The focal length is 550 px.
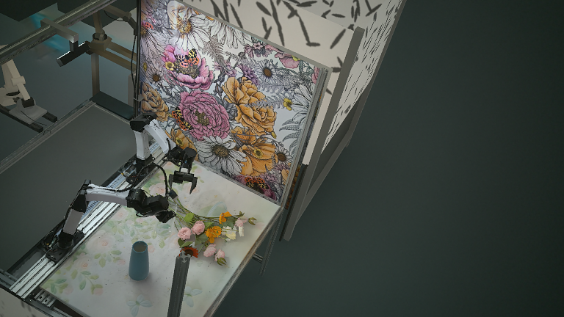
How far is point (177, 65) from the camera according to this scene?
2947 millimetres

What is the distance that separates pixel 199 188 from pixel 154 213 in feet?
2.181

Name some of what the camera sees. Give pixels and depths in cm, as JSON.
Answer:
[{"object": "pink peony spray", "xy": [199, 227], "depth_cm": 280.4}, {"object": "blue vase", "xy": [137, 249], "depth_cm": 258.0}, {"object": "pale pink flower spray", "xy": [220, 258], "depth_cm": 275.1}, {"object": "orange sunflower", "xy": [192, 251], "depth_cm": 276.6}]

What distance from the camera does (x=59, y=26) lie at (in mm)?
2255

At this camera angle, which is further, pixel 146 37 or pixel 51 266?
pixel 146 37

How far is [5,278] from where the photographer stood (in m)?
2.499

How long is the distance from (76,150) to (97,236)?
63.4 cm

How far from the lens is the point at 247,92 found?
2.842 m

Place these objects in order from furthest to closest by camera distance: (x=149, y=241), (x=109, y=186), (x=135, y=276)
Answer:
(x=109, y=186) → (x=149, y=241) → (x=135, y=276)

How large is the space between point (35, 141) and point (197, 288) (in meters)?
1.312

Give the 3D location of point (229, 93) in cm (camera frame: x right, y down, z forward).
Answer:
(-27.8, -34.4, 290.0)

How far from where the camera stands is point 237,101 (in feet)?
9.537

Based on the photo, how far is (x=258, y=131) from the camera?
296.8 centimetres

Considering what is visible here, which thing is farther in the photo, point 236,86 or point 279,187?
point 279,187

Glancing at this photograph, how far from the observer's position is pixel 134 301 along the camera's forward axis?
254.4 cm

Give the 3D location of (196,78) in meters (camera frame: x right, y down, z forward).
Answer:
(-0.459, -0.431, 2.940)

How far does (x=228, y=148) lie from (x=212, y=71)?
493 mm

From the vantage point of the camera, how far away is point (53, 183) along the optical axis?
2936mm
